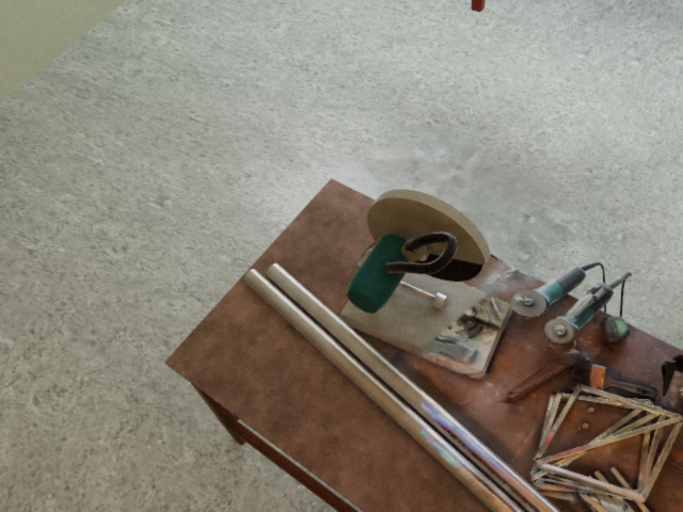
What depth does the camera see the steel pipe seen at column 312, row 330 at? -> roughly 1.84 m
Tell me how far into the scene the shiny steel pipes seen at column 306, row 302 sits, measured from the camera. -> roughly 1.90 m
The teal angle grinder seen at column 524, row 306 is how far from the camera? -> roughly 1.78 m
How much distance separates the camera from the tape measure seen at column 615, row 333? -> roughly 1.74 m
Camera distance of point column 364, row 345? -> roughly 1.79 m
Quick one: point column 412, row 292 nearer the lens than point column 430, row 206? (yes/no) -> no
